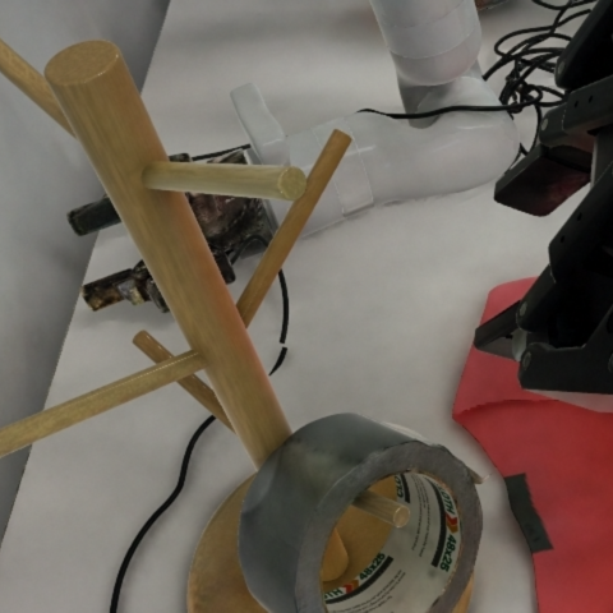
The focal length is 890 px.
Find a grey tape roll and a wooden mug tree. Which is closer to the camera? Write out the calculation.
Grey tape roll: pixel (318, 478), depth ≈ 36.9 cm
Wooden mug tree: pixel (156, 188), depth ≈ 27.8 cm
Comparison: 27.8 < 36.9
Answer: wooden mug tree
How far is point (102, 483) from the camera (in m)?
0.582
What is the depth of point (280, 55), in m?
0.888
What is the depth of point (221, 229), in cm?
65.7
